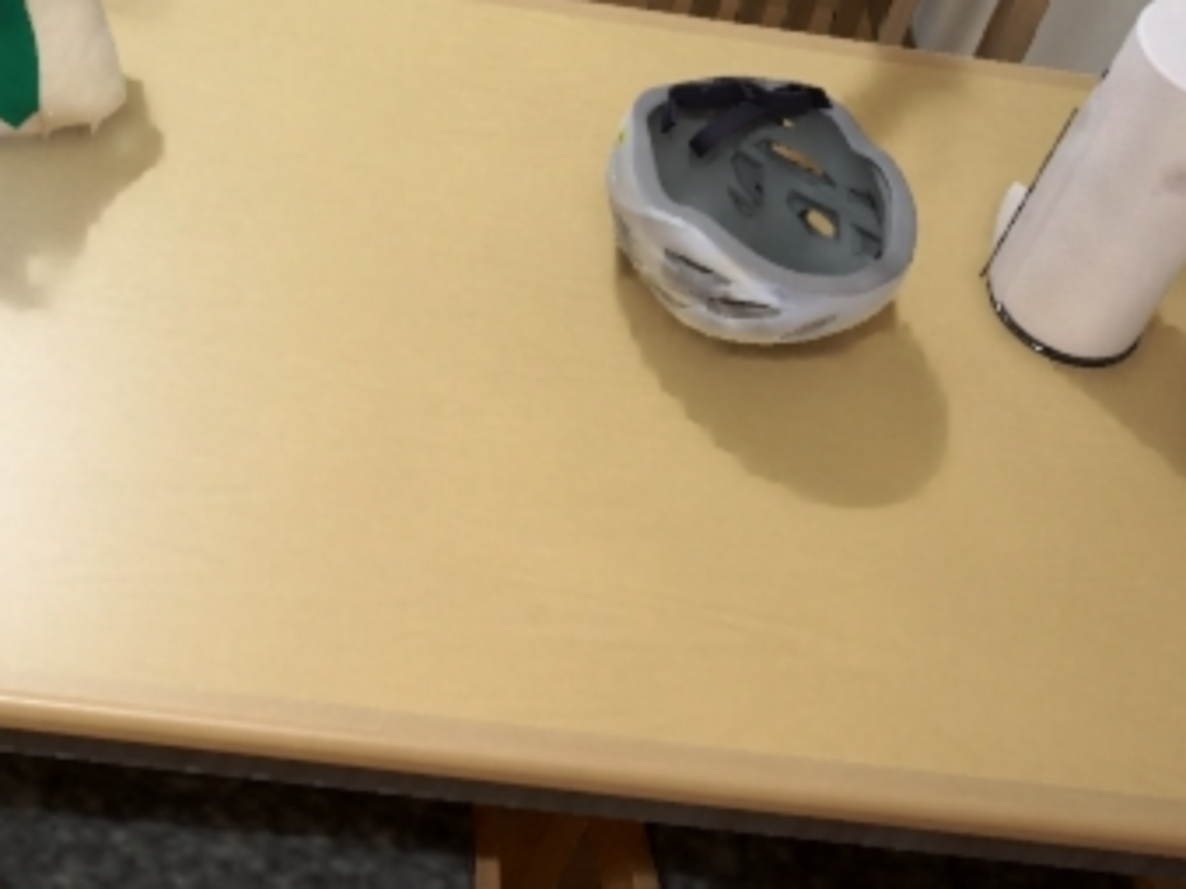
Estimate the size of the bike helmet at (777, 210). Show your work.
True span ≈ 22.3 cm
Edges: (612, 210), (916, 210)
Span in pixels = 916 - 612 = 304 px
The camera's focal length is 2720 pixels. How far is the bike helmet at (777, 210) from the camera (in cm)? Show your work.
Distance from the camera = focal length × true span / span in pixels = 2720 × 22.3 / 304 = 199.5 cm
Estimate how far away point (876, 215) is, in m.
2.06
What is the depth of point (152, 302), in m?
1.98
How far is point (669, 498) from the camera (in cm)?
193.9
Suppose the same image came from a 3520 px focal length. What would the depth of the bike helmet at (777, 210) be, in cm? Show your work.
Distance from the camera = focal length × true span / span in pixels = 3520 × 22.3 / 304 = 258.2 cm
